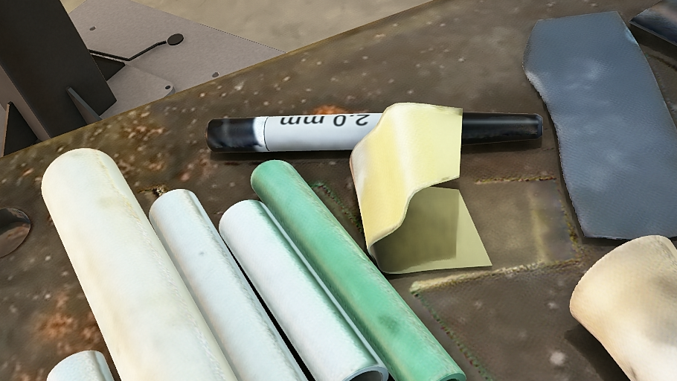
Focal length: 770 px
### Need depth of the short white pipe located at (251, 235) from the camera.
a: 29 cm
b: 75 cm
c: 46 cm
d: 120 cm
a

### Give me the direct distance from the thick cream pipe located at (161, 352) to the marker located at (344, 124).
a: 21 cm
b: 8 cm
c: 34 cm
d: 13 cm
d

### Depth of the marker located at (344, 124) from the viewer?
a: 20 cm
b: 33 cm
b

### Estimate depth: the grey sandpaper strip located at (578, 59).
a: 34 cm
b: 19 cm
a

